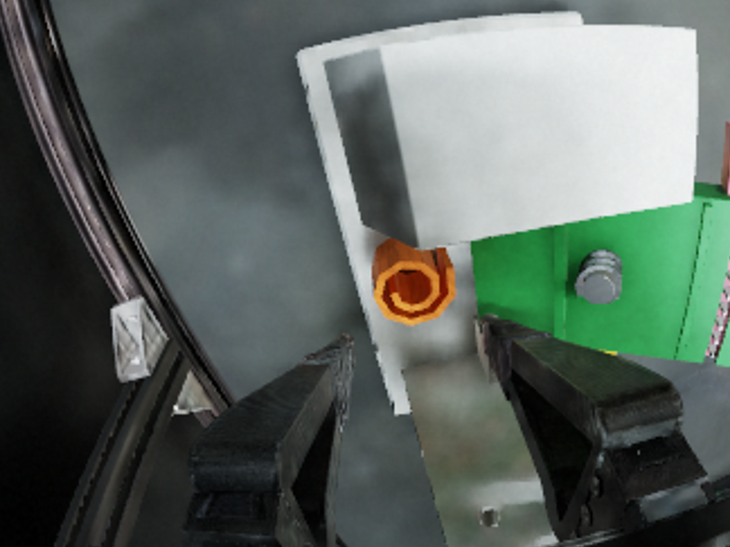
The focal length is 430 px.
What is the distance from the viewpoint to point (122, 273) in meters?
0.196

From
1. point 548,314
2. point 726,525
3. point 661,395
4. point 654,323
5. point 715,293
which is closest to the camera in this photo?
point 726,525

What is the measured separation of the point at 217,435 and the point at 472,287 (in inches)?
5.73

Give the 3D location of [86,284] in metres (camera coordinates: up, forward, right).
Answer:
(-0.003, 0.188, -0.140)

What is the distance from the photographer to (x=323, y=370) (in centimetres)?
11.7

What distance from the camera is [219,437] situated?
0.264 feet

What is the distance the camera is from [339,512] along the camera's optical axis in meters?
0.319

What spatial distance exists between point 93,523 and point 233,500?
0.302ft

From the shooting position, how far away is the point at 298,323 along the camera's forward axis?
8.94 inches

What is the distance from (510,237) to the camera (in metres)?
0.159

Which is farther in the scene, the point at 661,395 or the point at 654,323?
the point at 654,323

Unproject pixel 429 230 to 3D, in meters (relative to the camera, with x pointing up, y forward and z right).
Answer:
(0.006, 0.058, 0.009)

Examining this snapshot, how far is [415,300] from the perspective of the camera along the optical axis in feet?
0.575

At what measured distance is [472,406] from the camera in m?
0.188

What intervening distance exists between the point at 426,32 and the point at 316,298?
0.136 metres

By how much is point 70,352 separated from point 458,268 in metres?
0.181

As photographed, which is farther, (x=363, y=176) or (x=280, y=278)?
(x=280, y=278)

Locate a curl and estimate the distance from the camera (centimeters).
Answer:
(433, 296), 17.1 centimeters
